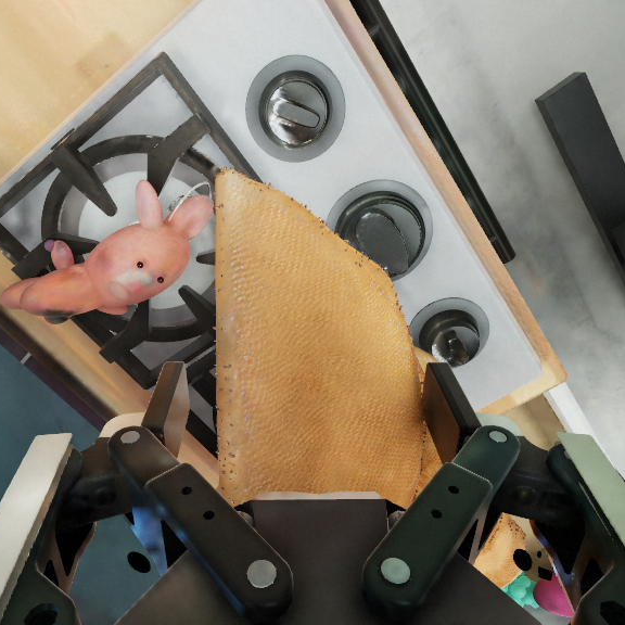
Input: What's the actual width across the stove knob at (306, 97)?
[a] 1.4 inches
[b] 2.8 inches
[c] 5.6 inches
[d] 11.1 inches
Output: [a]
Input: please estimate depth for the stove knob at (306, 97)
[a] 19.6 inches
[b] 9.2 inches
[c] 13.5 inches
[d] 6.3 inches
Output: [b]
